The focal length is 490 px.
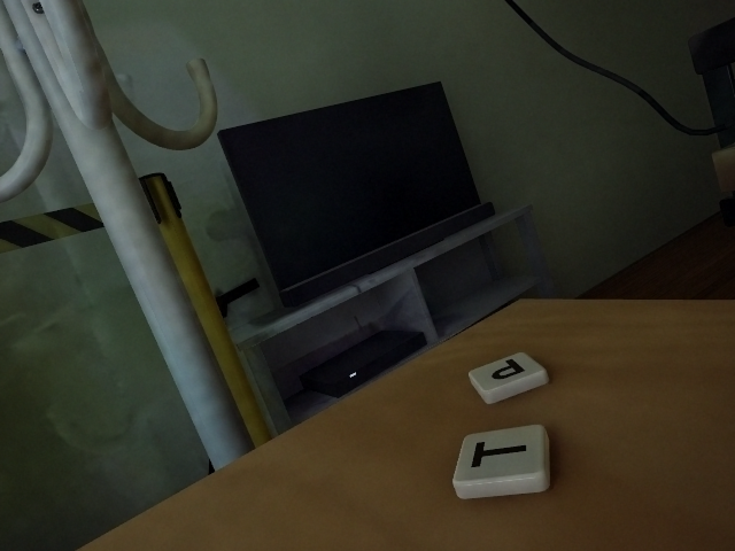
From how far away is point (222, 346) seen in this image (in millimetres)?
1064

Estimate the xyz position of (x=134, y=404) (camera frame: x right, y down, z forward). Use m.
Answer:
(-0.745, 0.414, 1.557)

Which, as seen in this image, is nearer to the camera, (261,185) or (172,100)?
(261,185)

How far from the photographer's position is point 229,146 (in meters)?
1.479

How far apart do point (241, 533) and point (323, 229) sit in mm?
1531

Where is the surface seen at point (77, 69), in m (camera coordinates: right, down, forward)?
(-0.161, -0.115, 0.270)

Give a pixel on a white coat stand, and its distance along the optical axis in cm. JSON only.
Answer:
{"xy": [61, 66], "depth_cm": 34.2}

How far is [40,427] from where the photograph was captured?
1.444m

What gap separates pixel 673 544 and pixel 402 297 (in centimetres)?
165.7

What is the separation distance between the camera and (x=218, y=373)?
409mm

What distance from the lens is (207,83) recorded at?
49.4 cm

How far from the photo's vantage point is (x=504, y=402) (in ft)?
0.434

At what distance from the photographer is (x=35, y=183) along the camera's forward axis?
4.796ft

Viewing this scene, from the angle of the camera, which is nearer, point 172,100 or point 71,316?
point 71,316

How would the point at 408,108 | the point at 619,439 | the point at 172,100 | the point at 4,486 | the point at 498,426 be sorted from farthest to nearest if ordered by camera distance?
1. the point at 408,108
2. the point at 172,100
3. the point at 4,486
4. the point at 498,426
5. the point at 619,439

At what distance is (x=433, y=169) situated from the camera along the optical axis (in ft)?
6.243

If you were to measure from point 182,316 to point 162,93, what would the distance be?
4.907 feet

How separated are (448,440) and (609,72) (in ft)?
1.187
